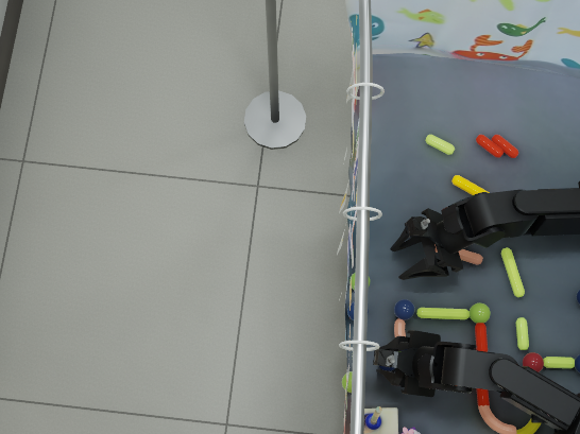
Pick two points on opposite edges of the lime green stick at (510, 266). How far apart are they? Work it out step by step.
True size ~ 8.9 cm
Edges: (505, 248), (520, 296)
Size in pixels = sqrt((520 - 505)**2 + (296 - 248)**2) = 50 px
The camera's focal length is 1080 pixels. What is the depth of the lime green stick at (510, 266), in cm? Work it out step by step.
Distance = focal length * true size / size in pixels = 1080 * 8.9 / 50 = 192.2 cm
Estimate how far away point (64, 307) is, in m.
2.624
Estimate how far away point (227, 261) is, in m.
2.658
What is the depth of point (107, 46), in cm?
283.8
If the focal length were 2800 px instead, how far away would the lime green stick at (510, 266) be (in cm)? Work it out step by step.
Distance = focal length * true size / size in pixels = 2800 * 8.9 / 50 = 498.4 cm
